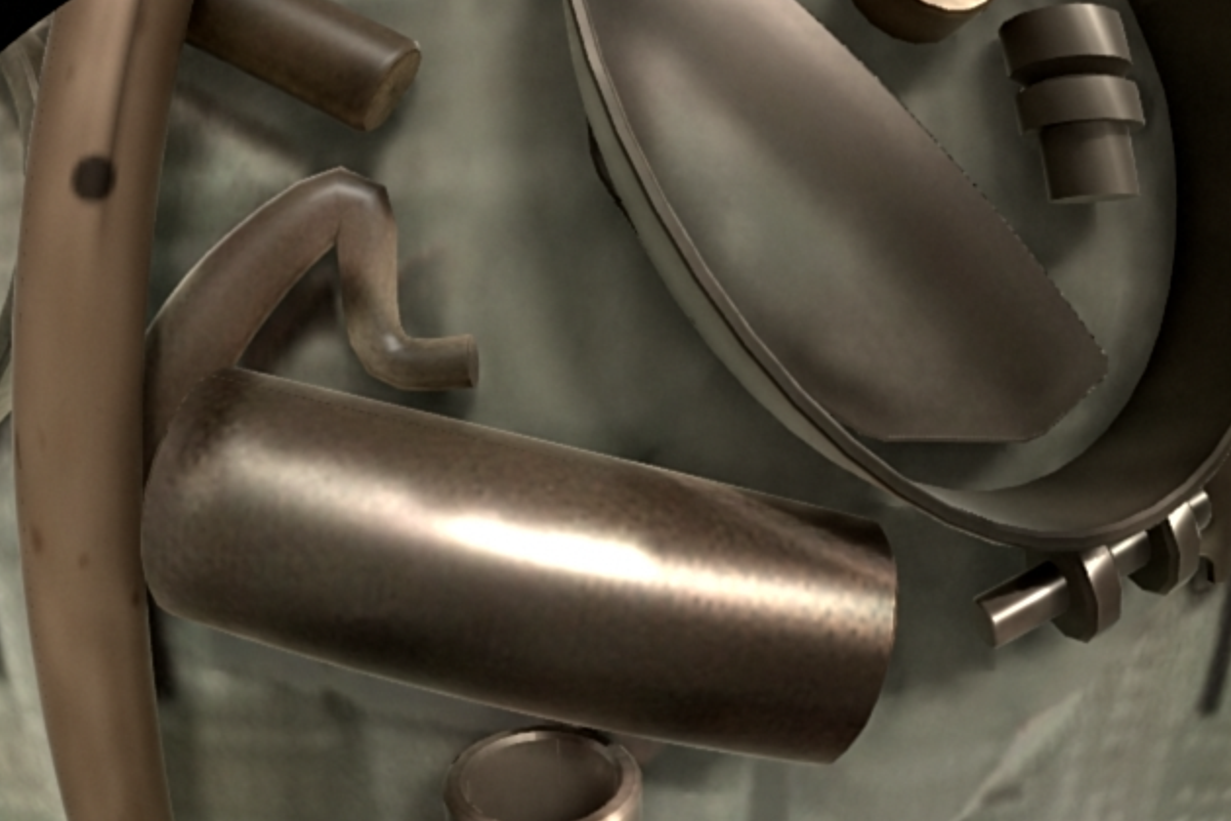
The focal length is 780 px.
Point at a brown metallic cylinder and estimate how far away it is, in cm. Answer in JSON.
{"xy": [503, 593], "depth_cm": 9.2}
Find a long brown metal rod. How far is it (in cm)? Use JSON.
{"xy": [57, 372], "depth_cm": 8.1}
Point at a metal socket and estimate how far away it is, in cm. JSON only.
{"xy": [534, 784], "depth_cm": 11.3}
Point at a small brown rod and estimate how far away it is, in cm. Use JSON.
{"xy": [352, 77], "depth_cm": 9.2}
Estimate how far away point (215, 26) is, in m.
0.091
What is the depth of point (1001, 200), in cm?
11.0
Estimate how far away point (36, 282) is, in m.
0.078
